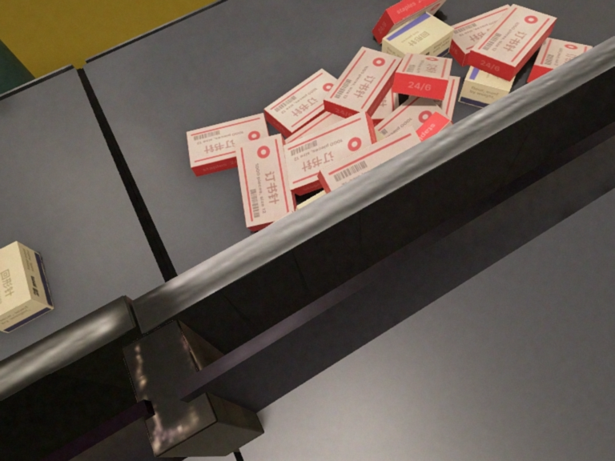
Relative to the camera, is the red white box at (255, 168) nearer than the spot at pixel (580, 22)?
Yes.
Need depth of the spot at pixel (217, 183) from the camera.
358 mm from the camera.
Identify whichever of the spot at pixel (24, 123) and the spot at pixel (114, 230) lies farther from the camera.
The farther one is the spot at pixel (24, 123).
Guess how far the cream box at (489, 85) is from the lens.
345 mm, roughly.
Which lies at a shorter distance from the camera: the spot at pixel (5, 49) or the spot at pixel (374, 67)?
Pretty sure it's the spot at pixel (374, 67).
